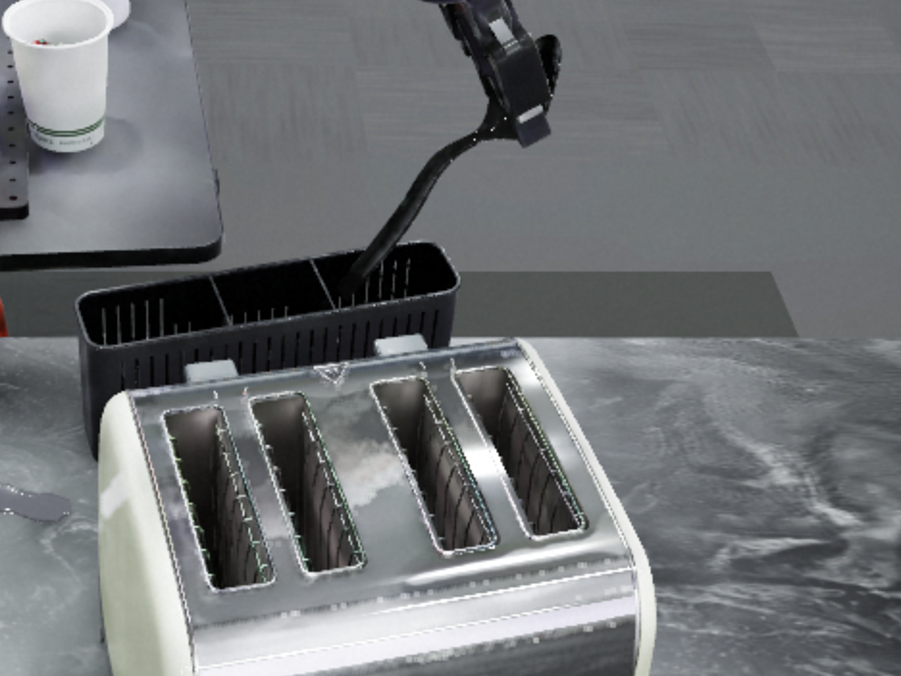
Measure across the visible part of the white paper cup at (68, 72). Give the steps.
Physical size ≈ 7.3 cm
Opposite edges: (17, 72), (107, 72)
Size in pixels = 107 − 17 = 90 px
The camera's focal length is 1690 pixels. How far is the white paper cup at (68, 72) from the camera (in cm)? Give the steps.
Distance from the camera = focal length × physical size / size in pixels = 1690 × 7.3 / 90 = 137.1 cm
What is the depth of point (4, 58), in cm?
150.3
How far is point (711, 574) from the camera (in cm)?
112.7
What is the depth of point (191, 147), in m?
1.443
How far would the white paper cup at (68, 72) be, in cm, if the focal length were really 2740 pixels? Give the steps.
Distance from the camera = focal length × physical size / size in pixels = 2740 × 7.3 / 90 = 222.2 cm
